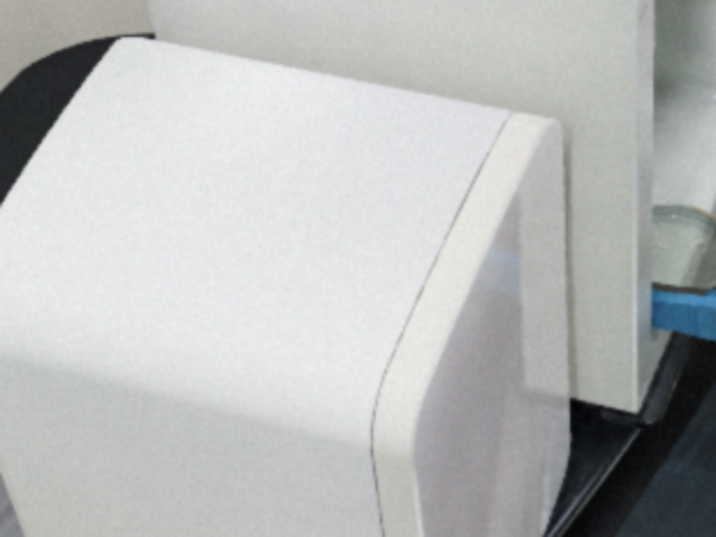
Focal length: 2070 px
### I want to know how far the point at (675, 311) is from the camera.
About 1.45m.

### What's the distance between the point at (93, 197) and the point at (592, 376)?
About 0.43m.

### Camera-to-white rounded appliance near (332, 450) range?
About 1.14m.

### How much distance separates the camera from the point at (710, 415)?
About 1.54m.

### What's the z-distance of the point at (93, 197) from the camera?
About 1.22m.

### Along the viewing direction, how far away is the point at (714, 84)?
About 1.65m.

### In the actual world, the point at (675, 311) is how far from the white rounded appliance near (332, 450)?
About 0.40m.

